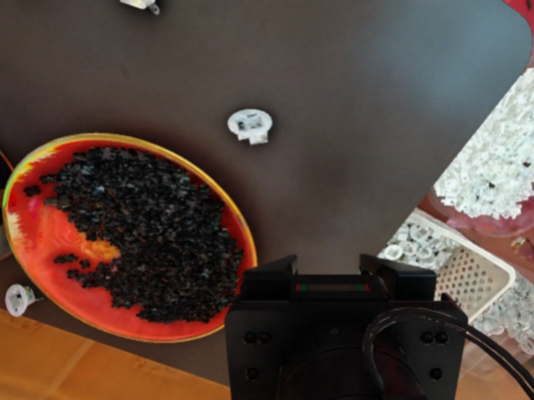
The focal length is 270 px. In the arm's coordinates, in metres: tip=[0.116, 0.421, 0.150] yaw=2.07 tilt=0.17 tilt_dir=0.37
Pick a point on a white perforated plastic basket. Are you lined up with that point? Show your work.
White perforated plastic basket: at (500, 286)
Spot straight below the gripper: (325, 229)
Offset right in the image ≈ 0.272 m
Offset up in the image ≈ -0.154 m
Image right, in the arm's axes = (cos(yaw), sin(yaw)) = (cos(2.07), sin(2.07)) = (-0.479, 0.878)
Image up, in the arm's axes = (-sin(yaw), cos(yaw)) = (-0.878, -0.479)
Move = offset right × image right + offset up × image up = 0.272 × (-0.479, 0.878) + (-0.154) × (-0.878, -0.479) = (0.005, 0.313) m
New position = tip + move = (0.116, 0.421) + (0.005, 0.313) = (0.121, 0.734) m
Length of the move = √(0.005² + 0.313²) = 0.313 m
Lined up (within 0.02 m)? 0.313 ≥ 0.02, so no
